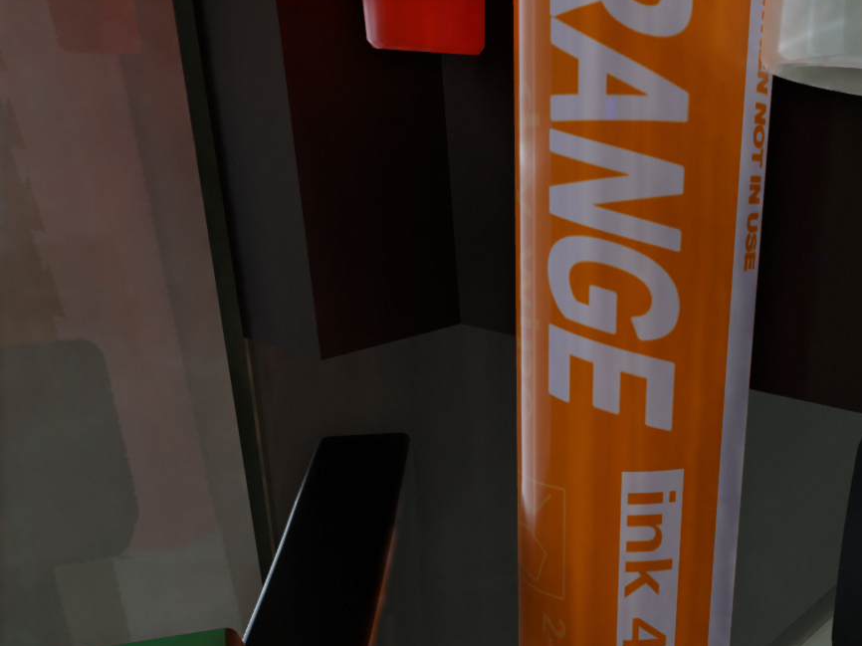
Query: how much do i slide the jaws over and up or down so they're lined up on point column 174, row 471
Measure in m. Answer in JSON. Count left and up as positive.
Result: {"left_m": 0.040, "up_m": 0.002}
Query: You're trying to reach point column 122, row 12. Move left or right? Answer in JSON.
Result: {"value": "left"}
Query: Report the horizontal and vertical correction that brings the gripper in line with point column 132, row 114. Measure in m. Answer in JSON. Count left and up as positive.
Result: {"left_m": 0.040, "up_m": 0.032}
